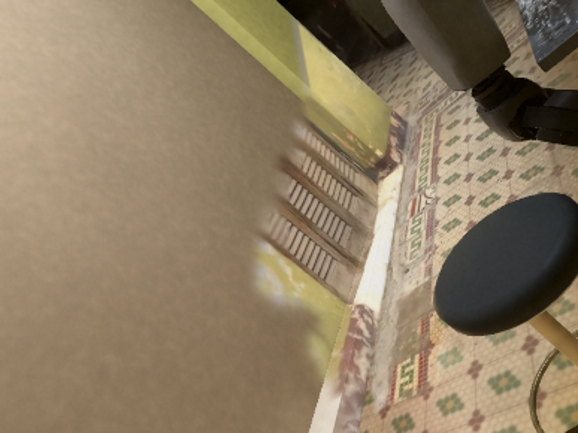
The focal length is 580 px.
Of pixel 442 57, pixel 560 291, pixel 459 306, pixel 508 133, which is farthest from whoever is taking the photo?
pixel 508 133

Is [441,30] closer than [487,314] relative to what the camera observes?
No

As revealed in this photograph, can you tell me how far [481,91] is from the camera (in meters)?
1.316

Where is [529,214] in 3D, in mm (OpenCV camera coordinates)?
(472, -2, 1193)

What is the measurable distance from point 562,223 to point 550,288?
0.131 meters

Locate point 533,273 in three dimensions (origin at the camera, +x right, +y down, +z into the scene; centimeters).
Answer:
(42.9, 10.4, 105.8)

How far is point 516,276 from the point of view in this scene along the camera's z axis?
1085 millimetres

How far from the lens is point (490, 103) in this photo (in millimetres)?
1316

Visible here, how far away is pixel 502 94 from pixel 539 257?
40.1 cm

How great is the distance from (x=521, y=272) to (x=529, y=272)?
0.67 inches

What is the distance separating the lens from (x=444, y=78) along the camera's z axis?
1.348 meters

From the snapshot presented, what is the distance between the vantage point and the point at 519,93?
4.199 feet

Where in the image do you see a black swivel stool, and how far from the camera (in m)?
[483,278], 1.158 m

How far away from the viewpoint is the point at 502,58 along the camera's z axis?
49.08 inches

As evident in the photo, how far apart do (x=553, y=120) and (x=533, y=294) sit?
383mm

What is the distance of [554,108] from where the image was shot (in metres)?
1.218

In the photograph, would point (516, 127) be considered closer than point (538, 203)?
No

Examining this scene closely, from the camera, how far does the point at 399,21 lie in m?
1.301
